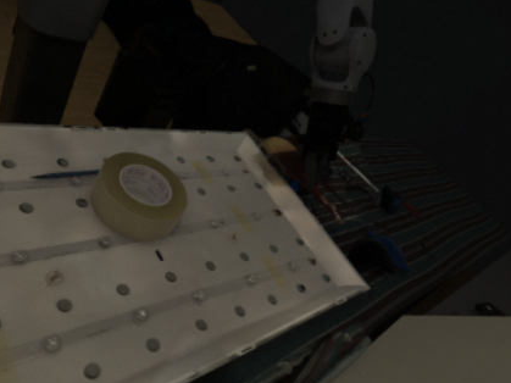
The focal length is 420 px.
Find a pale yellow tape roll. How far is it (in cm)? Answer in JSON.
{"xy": [129, 167], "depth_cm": 61.3}
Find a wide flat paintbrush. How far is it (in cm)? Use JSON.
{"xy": [285, 164], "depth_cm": 81.3}
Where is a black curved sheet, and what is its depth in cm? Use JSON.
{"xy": [361, 251], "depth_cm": 81.5}
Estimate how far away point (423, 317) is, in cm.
76.4
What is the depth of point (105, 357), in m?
0.448
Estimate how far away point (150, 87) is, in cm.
196.5
